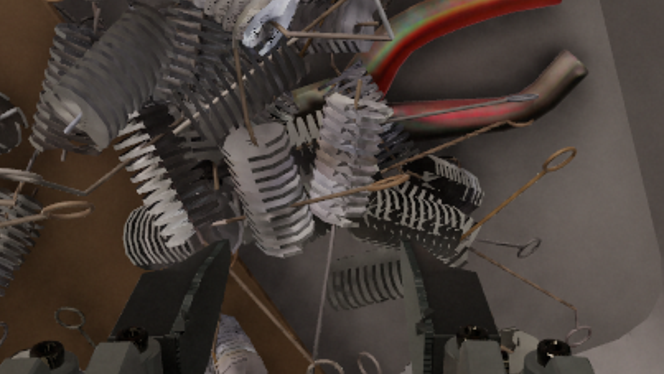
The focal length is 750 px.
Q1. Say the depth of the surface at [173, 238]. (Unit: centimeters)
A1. approximately 22.9cm

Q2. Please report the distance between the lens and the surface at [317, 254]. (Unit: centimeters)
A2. approximately 35.2cm

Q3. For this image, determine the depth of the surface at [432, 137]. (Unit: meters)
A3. approximately 0.290m

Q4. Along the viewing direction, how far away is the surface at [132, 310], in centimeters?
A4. approximately 14.2cm

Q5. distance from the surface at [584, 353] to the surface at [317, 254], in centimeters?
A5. approximately 14.8cm

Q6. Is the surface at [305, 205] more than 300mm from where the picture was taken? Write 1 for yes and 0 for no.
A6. 0

